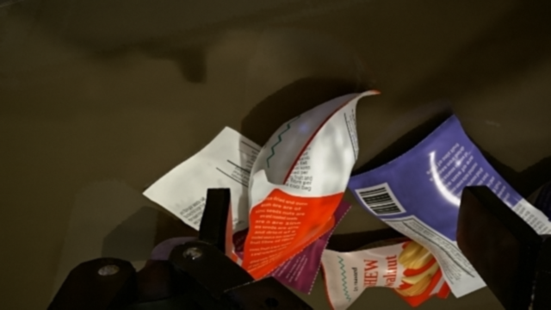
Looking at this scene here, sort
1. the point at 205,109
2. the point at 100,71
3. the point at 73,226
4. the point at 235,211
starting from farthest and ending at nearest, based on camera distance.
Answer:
the point at 73,226
the point at 235,211
the point at 205,109
the point at 100,71

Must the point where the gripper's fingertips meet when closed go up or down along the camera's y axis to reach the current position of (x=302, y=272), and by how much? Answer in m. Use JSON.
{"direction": "down", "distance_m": 0.057}

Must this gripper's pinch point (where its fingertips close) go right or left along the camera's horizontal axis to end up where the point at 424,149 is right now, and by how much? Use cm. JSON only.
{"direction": "right", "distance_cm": 5.3}

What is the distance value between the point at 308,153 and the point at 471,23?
0.289 ft

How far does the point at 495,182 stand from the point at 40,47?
0.225 m

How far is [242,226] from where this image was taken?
0.275 meters

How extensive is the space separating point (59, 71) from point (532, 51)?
21.0 centimetres

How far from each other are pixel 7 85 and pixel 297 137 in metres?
0.130

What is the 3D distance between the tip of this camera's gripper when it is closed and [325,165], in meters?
0.056

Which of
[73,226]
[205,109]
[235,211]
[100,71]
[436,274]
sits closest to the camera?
[100,71]

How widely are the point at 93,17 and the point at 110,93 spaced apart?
0.131 ft

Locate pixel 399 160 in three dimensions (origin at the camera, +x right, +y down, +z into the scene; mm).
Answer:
(64, 3, 259)

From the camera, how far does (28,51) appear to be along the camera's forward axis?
0.208 m

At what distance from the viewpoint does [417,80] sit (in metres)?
0.234

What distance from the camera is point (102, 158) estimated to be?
26.0 cm

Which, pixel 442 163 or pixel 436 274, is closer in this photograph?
pixel 442 163

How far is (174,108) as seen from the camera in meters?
0.238

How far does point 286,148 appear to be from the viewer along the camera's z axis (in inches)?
8.16

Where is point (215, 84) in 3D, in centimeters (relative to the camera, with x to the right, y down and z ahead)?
(-2.7, -3.2, 22.8)

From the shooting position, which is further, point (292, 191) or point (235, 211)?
point (235, 211)

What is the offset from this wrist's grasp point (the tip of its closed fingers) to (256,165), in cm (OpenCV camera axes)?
(-3.1, -1.1, 5.0)

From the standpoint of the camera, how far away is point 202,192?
10.61 inches

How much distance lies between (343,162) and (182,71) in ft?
0.270

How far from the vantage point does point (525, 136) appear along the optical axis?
269 mm

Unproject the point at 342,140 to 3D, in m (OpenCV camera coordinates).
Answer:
(0.030, -0.006, 0.223)

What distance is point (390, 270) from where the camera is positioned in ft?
1.036

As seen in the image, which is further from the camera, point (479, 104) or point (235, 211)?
point (235, 211)
